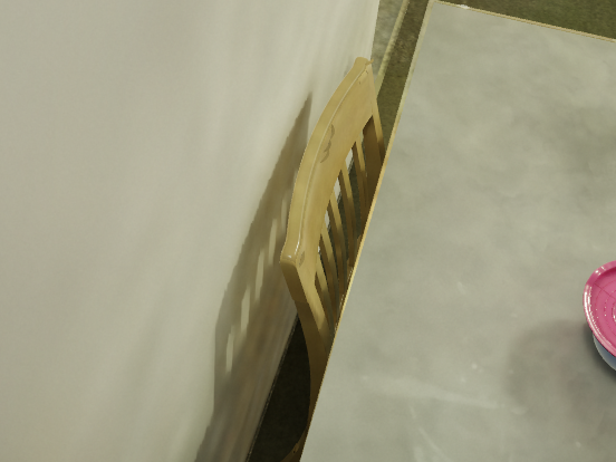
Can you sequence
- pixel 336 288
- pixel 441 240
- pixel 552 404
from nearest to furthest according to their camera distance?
pixel 552 404 < pixel 441 240 < pixel 336 288

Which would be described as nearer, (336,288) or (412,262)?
(412,262)

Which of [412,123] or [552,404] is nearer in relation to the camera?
[552,404]

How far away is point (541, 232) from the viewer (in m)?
1.230

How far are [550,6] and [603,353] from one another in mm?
2010

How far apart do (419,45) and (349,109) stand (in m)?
0.341

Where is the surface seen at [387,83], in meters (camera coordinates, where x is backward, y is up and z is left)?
(-2.486, 0.476, -0.257)

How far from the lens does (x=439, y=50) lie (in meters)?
1.465

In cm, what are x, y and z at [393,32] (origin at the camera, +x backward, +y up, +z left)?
(-262.5, 67.3, -29.1)

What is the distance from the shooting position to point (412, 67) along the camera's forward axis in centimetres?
143.5

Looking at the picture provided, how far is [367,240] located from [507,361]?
27.6cm

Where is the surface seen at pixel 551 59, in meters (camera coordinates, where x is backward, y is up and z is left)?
(-1.469, 0.327, -0.466)

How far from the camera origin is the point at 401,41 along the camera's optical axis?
2604 mm

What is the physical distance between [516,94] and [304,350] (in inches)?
33.30

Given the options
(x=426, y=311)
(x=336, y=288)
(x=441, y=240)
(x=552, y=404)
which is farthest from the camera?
(x=336, y=288)

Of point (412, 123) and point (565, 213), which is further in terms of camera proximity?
point (412, 123)

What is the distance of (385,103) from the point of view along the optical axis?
243.3 centimetres

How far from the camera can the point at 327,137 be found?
1.144 metres

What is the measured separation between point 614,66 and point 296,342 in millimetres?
973

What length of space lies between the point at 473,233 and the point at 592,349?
0.814 ft

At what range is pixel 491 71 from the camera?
1.440 meters

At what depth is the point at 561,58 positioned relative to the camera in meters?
1.472

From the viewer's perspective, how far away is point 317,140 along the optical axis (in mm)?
1128
